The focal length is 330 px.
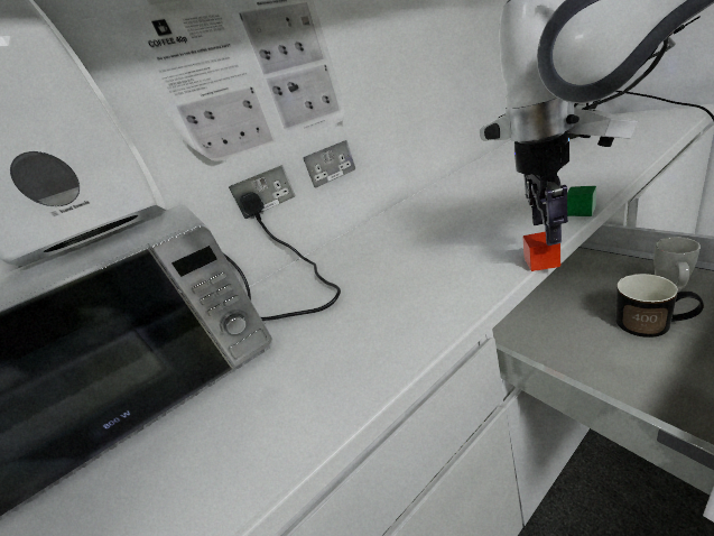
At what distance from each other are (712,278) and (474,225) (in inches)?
20.32

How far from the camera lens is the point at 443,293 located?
23.50 inches

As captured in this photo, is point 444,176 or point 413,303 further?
point 444,176

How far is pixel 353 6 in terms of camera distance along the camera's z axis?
0.86 m

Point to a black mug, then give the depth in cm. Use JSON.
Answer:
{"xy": [633, 315], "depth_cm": 58.6}

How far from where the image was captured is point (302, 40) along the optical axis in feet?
2.67

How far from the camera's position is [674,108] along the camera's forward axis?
105.1 centimetres

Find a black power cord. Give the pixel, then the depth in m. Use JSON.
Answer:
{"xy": [247, 202], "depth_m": 0.818}

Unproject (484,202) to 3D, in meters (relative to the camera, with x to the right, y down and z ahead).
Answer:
(0.360, -0.183, 0.884)

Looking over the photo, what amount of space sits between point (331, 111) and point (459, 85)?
0.52 meters

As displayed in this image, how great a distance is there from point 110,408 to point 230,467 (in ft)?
0.69

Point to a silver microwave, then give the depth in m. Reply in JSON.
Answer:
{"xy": [142, 319], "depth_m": 0.496}

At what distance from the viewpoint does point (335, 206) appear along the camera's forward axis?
0.97m

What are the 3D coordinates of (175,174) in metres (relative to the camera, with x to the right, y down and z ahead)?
(-0.386, -0.204, 0.747)

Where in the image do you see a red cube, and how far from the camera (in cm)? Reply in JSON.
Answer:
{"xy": [534, 245], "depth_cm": 54.6}

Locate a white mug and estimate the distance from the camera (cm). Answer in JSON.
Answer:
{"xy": [683, 251], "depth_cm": 65.4}

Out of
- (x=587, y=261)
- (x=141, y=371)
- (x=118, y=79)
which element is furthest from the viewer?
(x=587, y=261)

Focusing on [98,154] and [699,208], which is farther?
[699,208]

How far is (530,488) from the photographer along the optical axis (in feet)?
2.69

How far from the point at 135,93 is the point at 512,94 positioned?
0.70 metres

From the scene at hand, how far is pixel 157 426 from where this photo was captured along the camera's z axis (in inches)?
21.53

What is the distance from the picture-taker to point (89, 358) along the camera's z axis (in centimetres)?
47.6
